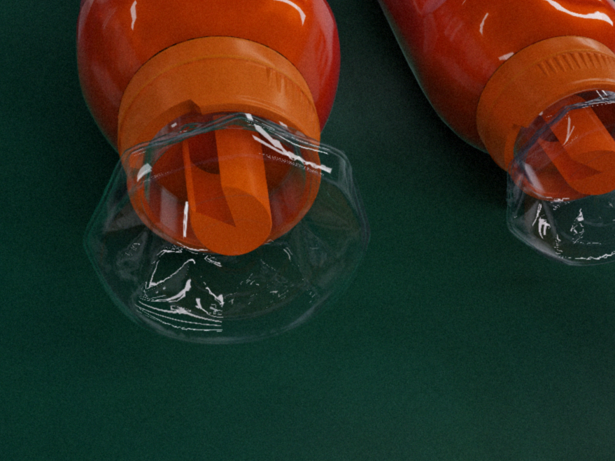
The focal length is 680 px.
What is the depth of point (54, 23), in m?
0.293
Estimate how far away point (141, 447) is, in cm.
15.0
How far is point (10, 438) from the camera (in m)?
0.145
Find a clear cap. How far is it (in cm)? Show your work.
Location: (252, 227)
Edges: (110, 177), (346, 288)
Span in pixels = sqrt((346 - 110)^2 + (288 - 177)^2) = 261 px
Actual span: about 6.2 cm
Depth = focal length * actual span / span in pixels = 680 * 6.2 / 261 = 16.2 cm
